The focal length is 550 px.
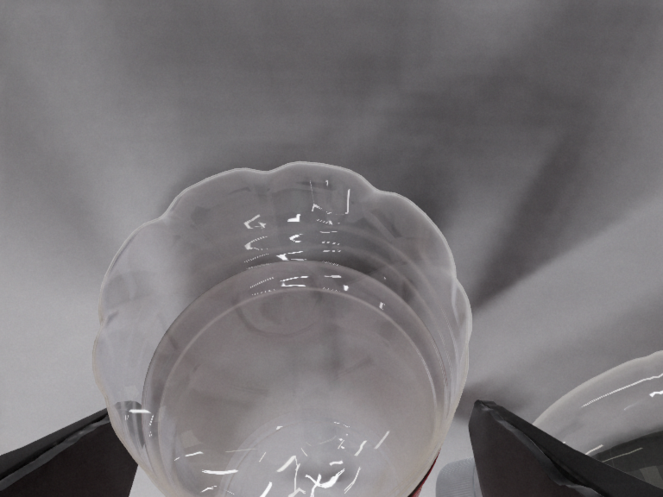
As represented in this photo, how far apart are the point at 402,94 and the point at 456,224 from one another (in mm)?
38

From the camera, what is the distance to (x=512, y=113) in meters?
0.100

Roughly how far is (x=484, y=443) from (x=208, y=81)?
0.101 metres

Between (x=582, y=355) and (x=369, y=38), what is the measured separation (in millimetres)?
128

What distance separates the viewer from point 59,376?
0.189 meters

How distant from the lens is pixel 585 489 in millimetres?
84

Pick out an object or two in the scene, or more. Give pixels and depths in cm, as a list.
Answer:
- clear plastic bottle (265, 356): 8.1 cm

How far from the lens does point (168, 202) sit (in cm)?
12.0

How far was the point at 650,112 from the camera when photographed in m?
0.100

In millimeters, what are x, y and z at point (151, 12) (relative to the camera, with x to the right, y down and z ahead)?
(-28, -37, 86)

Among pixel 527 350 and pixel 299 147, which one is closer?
pixel 299 147

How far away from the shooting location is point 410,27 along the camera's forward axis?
88 mm

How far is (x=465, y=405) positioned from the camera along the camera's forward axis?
0.665 ft

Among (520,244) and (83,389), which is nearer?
(520,244)

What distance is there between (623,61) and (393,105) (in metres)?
0.039

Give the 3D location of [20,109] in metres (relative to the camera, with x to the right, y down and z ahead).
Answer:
(-0.058, -0.026, 0.101)

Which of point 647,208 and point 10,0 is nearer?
point 10,0

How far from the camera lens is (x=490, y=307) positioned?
15.1cm
